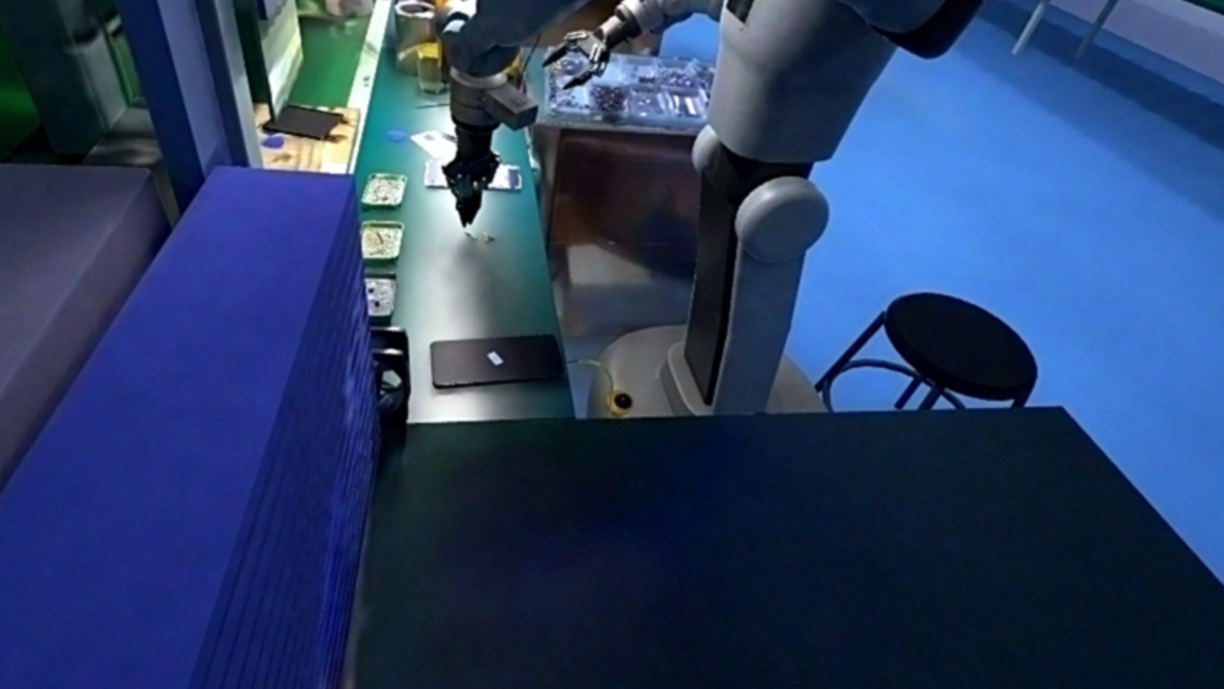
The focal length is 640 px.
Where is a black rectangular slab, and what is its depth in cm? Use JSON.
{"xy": [473, 371], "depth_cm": 79.6}
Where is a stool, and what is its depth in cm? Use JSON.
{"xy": [952, 352], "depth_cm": 139.2}
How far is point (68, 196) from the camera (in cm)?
43.2
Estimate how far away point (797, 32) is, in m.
0.820
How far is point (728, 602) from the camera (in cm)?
62.2
